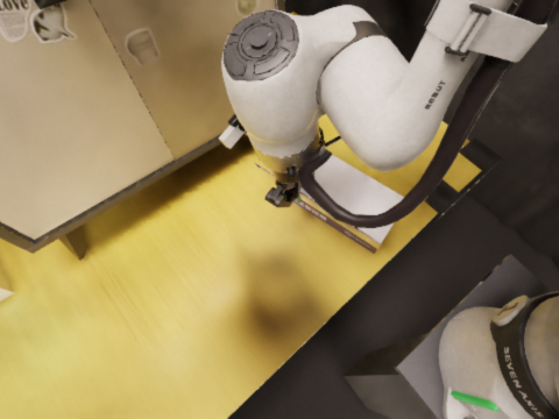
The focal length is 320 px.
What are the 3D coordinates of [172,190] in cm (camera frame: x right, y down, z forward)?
(-24.1, -4.5, 77.1)

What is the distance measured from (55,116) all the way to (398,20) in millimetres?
1403

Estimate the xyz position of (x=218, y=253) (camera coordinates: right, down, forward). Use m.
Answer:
(-0.126, 0.092, 0.695)

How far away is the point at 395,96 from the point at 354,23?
0.317ft

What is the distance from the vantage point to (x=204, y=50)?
0.510 meters

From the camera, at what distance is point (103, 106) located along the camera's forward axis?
1.568 ft

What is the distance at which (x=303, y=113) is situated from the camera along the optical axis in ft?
1.030

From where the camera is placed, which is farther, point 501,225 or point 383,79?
point 501,225

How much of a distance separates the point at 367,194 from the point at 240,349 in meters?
0.413

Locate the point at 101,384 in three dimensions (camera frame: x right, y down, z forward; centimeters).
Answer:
(-30.3, 30.3, 59.2)

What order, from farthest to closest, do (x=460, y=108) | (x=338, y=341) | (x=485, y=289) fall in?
(x=338, y=341)
(x=485, y=289)
(x=460, y=108)

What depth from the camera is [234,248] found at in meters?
0.698

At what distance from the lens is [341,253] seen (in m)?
0.683

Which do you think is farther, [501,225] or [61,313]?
[501,225]

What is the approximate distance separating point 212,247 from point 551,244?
1.521 meters

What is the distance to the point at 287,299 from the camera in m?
0.643

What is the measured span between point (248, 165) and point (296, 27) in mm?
537

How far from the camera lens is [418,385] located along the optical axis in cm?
36.5

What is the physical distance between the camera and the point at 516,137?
3.938ft

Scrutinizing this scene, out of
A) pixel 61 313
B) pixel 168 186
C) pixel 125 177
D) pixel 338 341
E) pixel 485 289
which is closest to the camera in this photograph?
pixel 485 289

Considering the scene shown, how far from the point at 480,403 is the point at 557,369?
11.3 centimetres

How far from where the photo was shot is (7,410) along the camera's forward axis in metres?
0.583

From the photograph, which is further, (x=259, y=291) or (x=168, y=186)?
(x=168, y=186)
